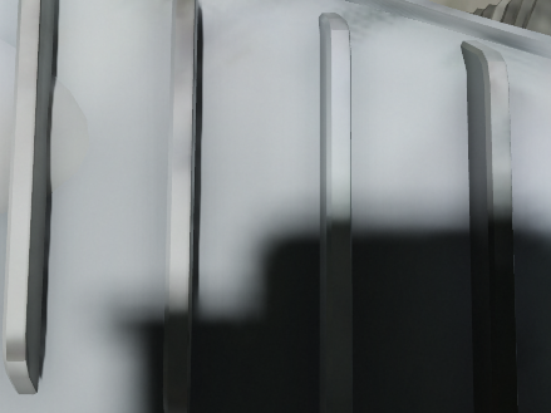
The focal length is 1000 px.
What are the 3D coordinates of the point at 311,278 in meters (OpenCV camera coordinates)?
(0.005, 0.010, 0.138)

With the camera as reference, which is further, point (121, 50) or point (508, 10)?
point (508, 10)

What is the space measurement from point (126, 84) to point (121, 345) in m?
0.037

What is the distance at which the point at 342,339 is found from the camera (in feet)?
0.416

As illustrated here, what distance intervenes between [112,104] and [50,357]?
3.6cm

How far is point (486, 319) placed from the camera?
0.428 ft

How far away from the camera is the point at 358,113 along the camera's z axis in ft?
0.464

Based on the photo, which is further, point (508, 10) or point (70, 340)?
point (508, 10)

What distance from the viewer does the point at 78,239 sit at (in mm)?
137

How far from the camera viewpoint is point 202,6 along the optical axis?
143 millimetres

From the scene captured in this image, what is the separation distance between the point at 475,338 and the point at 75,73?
0.217ft

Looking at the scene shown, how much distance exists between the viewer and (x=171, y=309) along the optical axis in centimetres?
12.6

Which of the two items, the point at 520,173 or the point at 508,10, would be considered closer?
the point at 520,173

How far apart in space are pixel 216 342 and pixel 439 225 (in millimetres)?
35

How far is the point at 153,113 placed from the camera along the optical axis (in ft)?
0.459

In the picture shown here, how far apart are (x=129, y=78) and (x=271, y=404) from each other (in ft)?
0.163

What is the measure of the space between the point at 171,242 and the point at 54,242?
2.0 cm

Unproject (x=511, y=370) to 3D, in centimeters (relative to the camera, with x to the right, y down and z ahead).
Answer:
(2.9, 2.1, 12.7)

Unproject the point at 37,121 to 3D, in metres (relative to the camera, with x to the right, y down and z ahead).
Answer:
(-0.031, -0.011, 0.129)

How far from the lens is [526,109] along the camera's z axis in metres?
0.143

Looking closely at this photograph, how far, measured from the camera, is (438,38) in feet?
0.482
